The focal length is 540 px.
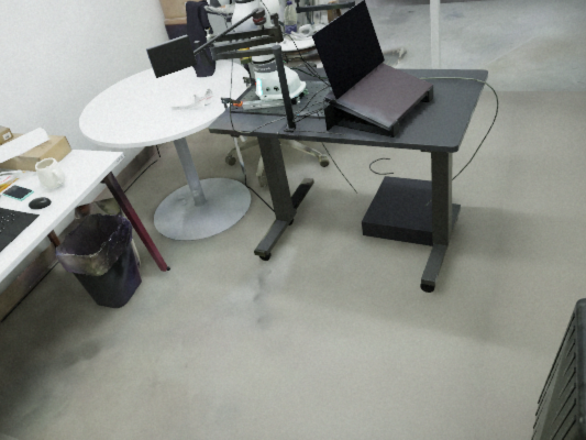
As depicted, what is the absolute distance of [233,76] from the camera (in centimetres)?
285.5

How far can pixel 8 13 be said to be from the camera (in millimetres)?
2680

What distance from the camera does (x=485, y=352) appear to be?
2.18m

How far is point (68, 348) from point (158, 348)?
467mm

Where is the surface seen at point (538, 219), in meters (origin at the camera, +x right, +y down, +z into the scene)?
(1.196, -0.003, 2.712)

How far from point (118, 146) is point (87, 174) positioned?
9.64 inches

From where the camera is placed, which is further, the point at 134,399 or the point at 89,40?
the point at 89,40

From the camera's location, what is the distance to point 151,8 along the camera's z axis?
12.180ft

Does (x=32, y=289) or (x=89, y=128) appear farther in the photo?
(x=32, y=289)

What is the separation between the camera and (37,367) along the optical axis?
2492mm

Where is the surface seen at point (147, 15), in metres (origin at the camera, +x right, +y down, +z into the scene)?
(-0.994, -1.396, 3.688)

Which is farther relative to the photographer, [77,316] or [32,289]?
[32,289]

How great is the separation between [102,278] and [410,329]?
1431 millimetres

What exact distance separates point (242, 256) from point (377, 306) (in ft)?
2.59

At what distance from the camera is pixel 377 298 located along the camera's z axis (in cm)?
248.4

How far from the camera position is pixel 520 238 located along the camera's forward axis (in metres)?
2.63

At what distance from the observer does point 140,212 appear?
3.34 metres
